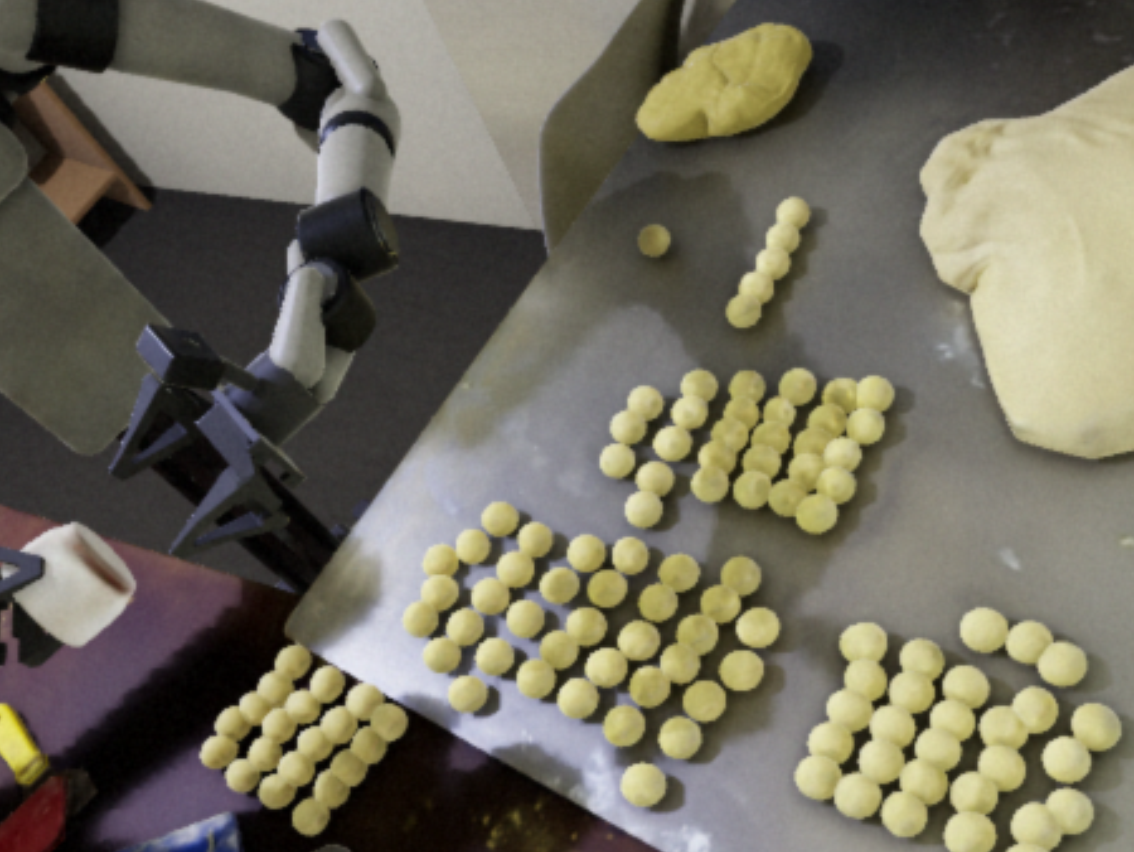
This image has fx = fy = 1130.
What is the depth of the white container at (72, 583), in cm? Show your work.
Physical size ≈ 7.6 cm
Endpoints: (30, 541), (110, 622)
Size in pixels = √((110 - 30)² + (622 - 541)²) = 114 px
Distance from the camera = focal length × physical size / size in pixels = 1130 × 7.6 / 114 = 75.3 cm
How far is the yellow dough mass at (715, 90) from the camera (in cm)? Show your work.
Physical size ≈ 19.5 cm
Endpoints: (637, 120), (811, 55)
Size in pixels = √((811 - 637)² + (120 - 55)²) = 186 px
Distance from the camera = focal length × physical size / size in pixels = 1130 × 19.5 / 186 = 118.5 cm
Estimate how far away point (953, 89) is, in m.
1.156
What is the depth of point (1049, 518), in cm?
89.7
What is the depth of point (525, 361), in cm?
116.4
